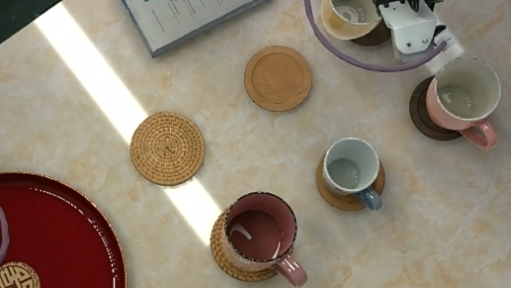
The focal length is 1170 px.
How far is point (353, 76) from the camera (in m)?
1.59
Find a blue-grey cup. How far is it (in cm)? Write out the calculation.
Position in the image: (350, 169)
Edges: (323, 178), (378, 173)
Span in pixels = sqrt((378 - 323)^2 + (178 - 173)^2) = 55 px
Physical span: about 6.9 cm
Depth = focal length * physical span / span in pixels = 1170 * 6.9 / 55 = 146.8 cm
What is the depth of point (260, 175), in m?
1.57
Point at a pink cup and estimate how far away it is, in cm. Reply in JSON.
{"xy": [271, 218], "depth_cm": 154.8}
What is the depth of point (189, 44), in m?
1.60
